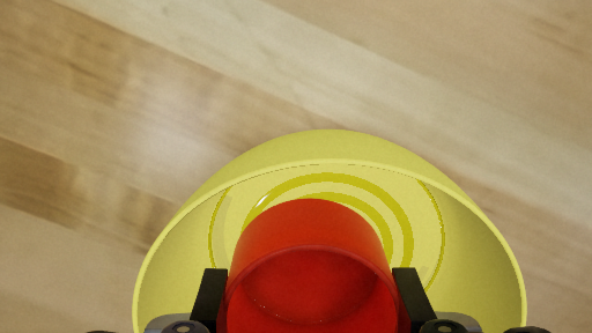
From this vantage point, how far off is the point at (298, 45)? Report lengths in cm. 21.1 cm
Is the point at (464, 126) at less than 30 cm from the camera? Return a boolean. true
How far is the point at (119, 217) from me, looking through this camera? Report lengths in cm. 24.3 cm
If I'm looking through this camera, how far away is the point at (124, 103)? Report lengths in cm. 22.1 cm
If I'm looking through this camera, how far away is the point at (354, 68)? Report lengths in cm. 21.5 cm
Find the distance between the point at (436, 98) and the camera. Report lengths in cm. 21.9 cm
